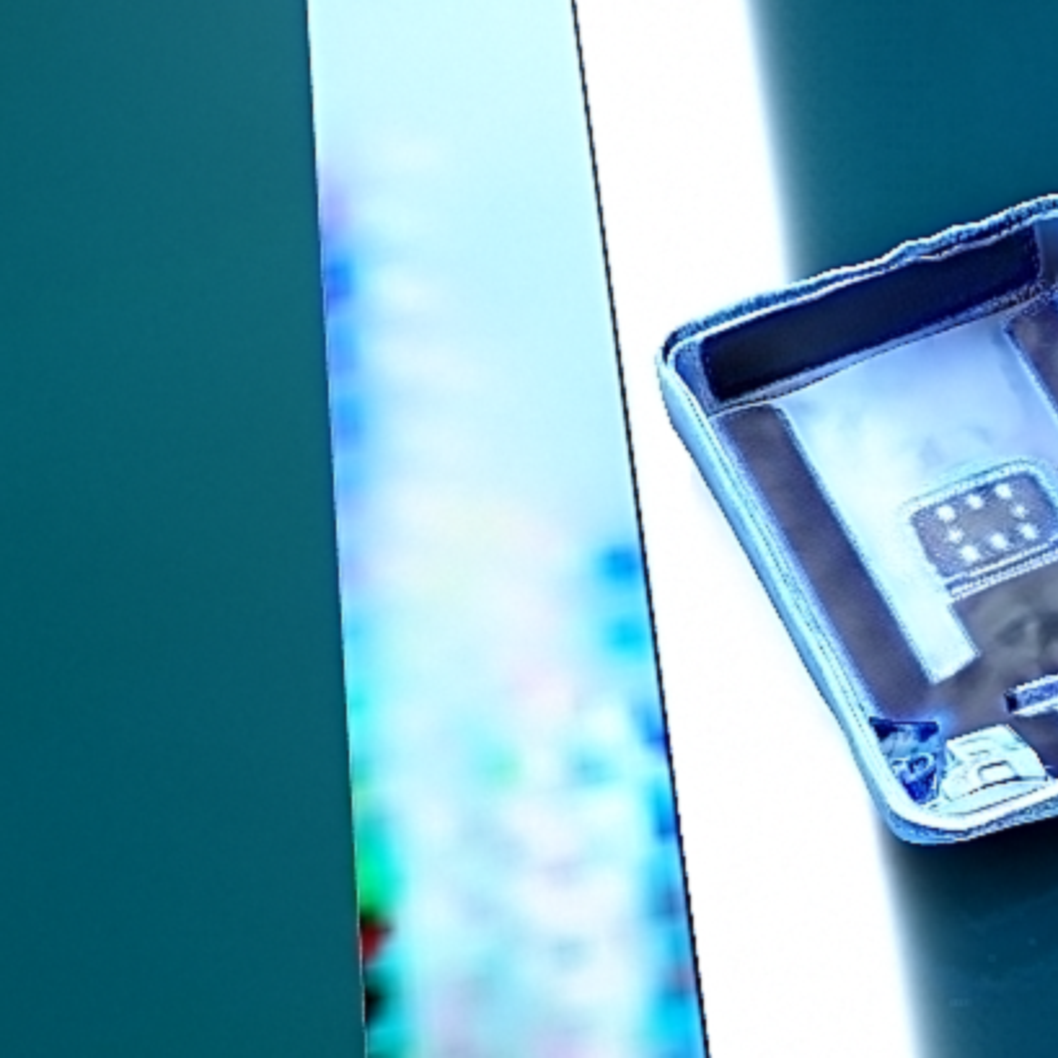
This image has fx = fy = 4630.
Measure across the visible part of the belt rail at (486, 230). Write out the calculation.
Real size ≈ 4.1 cm
Opposite edges: (320, 239), (602, 224)
Size in pixels = √((602 − 320)² + (239 − 224)²) = 282 px
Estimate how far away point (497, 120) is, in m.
0.682
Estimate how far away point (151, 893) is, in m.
0.582
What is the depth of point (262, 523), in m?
0.629
